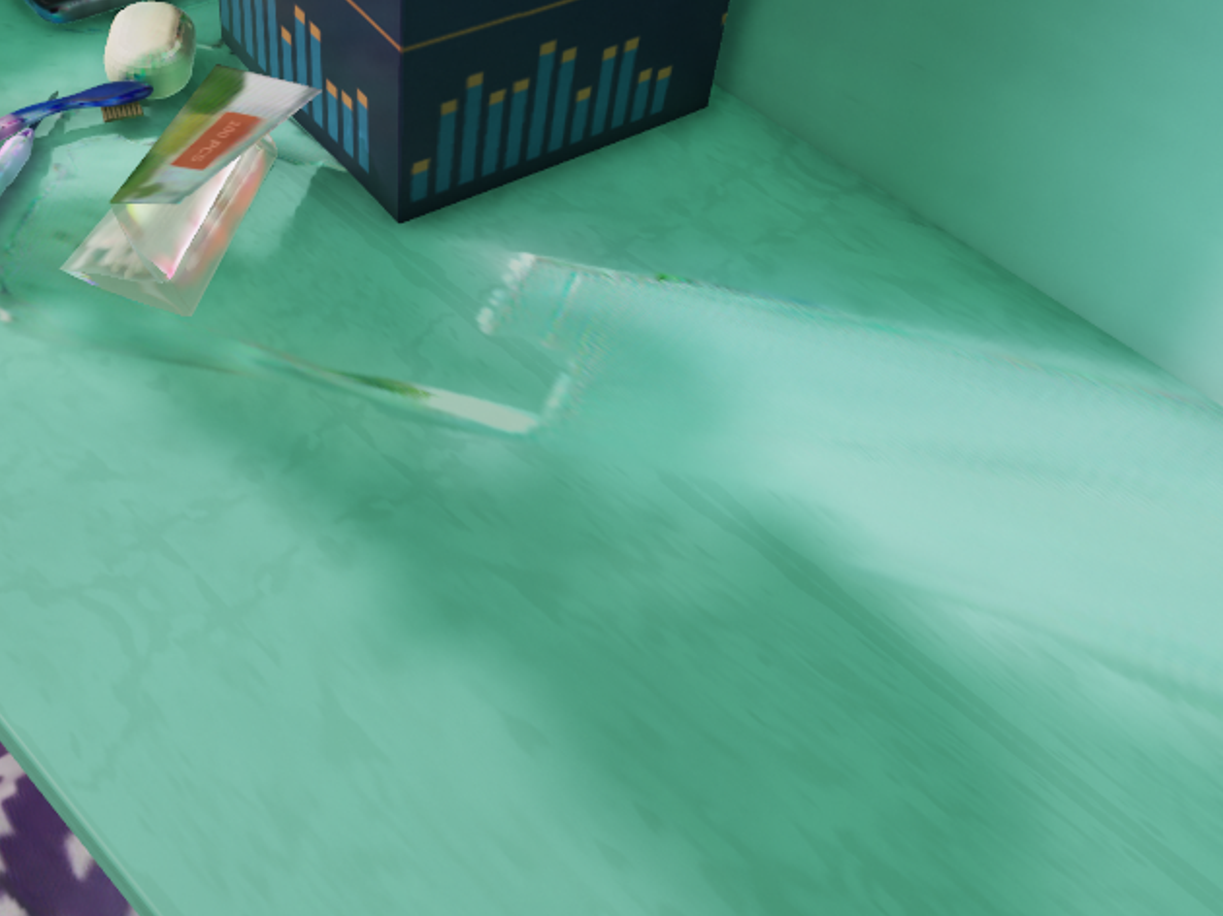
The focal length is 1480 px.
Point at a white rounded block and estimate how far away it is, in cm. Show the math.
Pixel: (158, 45)
Endpoints: (105, 50), (195, 50)
Apparent size = 195 - 105 = 90 px
True size ≈ 4.2 cm
Depth = focal length · true size / apparent size = 1480 · 4.2 / 90 = 69.1 cm
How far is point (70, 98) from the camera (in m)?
0.690
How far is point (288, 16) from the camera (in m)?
0.682
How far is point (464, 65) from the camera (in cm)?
63.7
